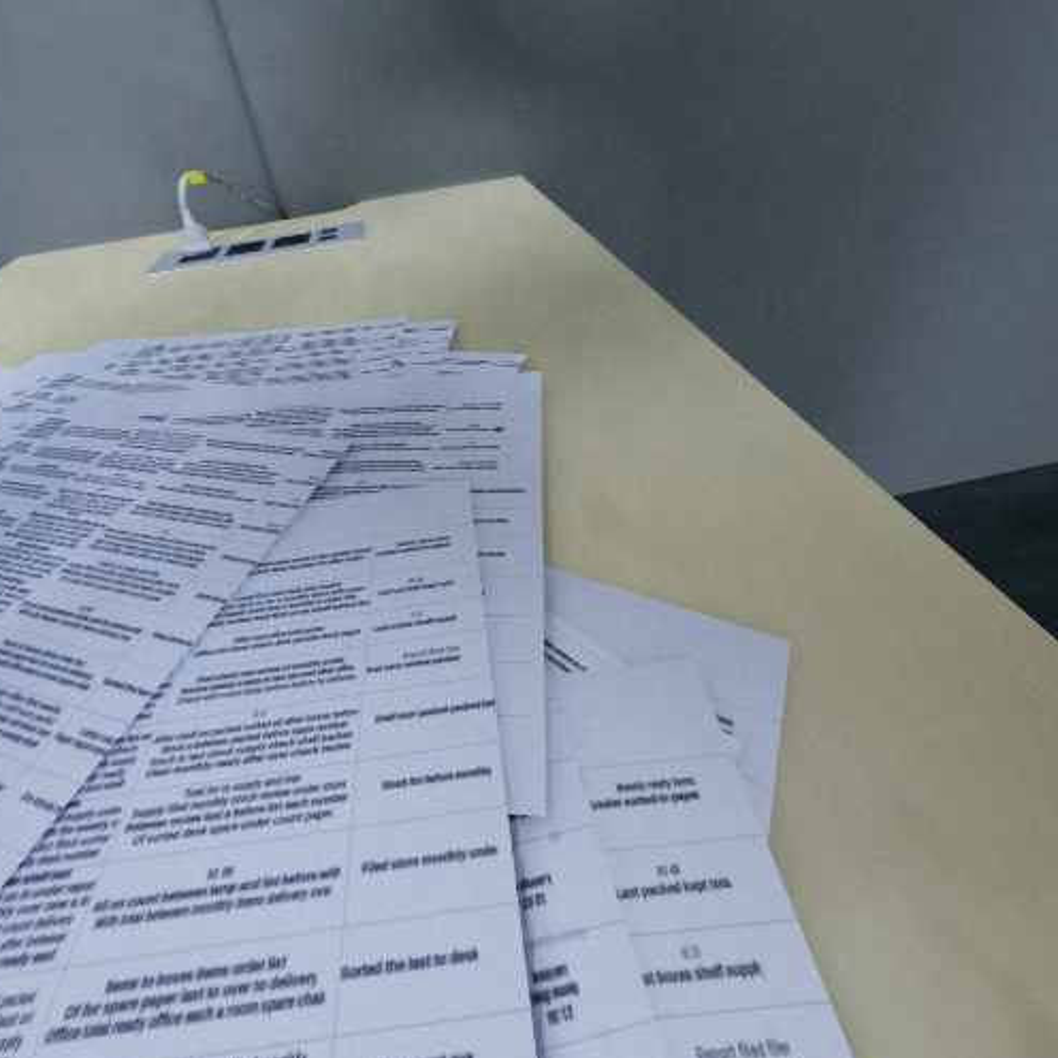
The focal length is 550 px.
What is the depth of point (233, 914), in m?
0.115
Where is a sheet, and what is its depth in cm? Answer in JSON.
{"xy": [736, 683], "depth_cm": 15.3}
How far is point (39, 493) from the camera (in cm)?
24.2
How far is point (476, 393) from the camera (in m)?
0.274
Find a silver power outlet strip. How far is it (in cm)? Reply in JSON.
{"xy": [231, 250], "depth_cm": 55.3}
